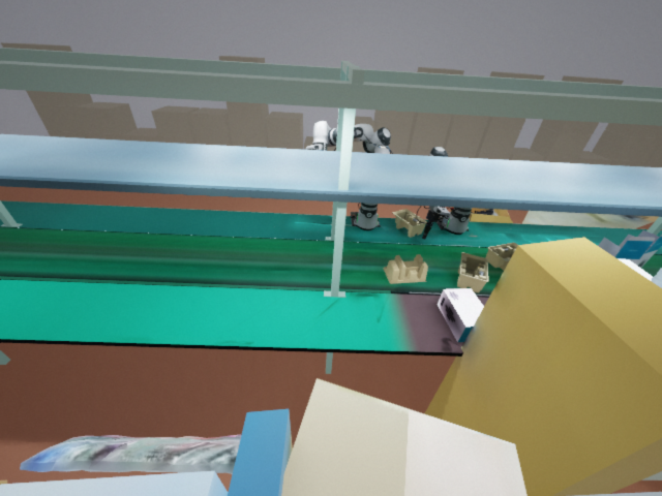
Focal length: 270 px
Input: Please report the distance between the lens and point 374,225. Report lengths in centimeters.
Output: 195 cm
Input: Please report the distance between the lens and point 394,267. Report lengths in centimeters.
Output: 149 cm
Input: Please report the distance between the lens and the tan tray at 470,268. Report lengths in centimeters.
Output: 164 cm
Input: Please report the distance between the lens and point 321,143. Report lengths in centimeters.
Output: 159 cm
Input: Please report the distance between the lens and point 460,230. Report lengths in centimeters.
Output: 194 cm
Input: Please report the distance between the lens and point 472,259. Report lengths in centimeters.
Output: 161 cm
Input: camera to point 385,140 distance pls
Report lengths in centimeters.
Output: 181 cm
